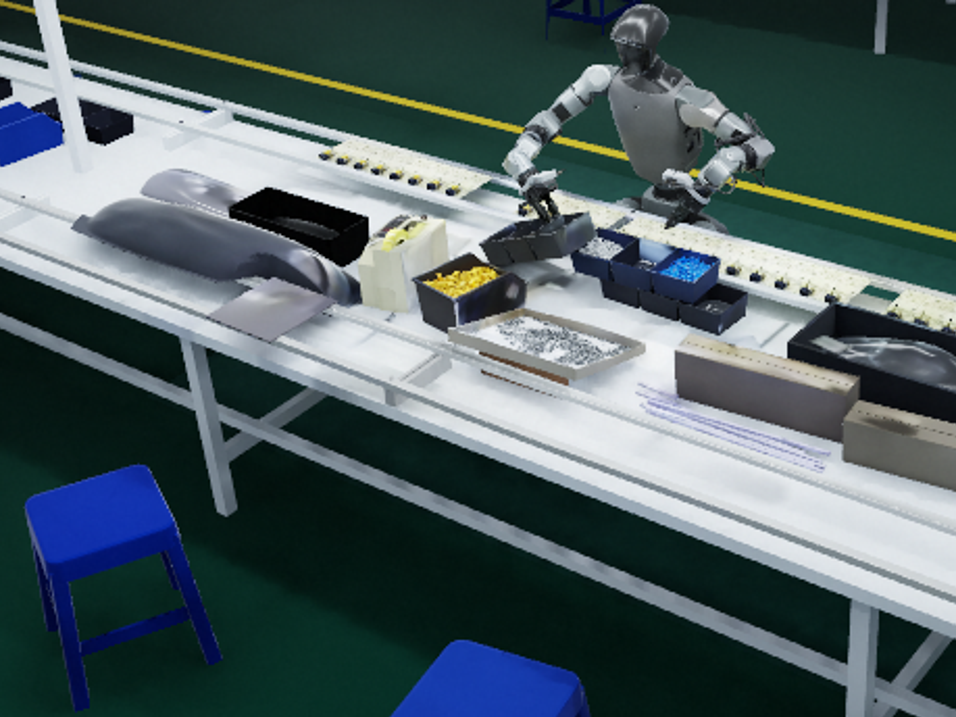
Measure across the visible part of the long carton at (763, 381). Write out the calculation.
Actual span ≈ 14.1 cm
Edges: (753, 418), (771, 354)
Span in the image = √((771 − 753)² + (418 − 354)²) = 66 px
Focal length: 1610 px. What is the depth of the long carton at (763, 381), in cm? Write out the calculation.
Depth = focal length × actual span / span in the image = 1610 × 14.1 / 66 = 344.0 cm
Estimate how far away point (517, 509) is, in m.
4.306
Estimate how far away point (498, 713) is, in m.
3.089
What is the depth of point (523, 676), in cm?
317.3
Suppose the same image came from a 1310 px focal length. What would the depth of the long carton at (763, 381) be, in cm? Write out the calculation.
Depth = focal length × actual span / span in the image = 1310 × 14.1 / 66 = 279.9 cm
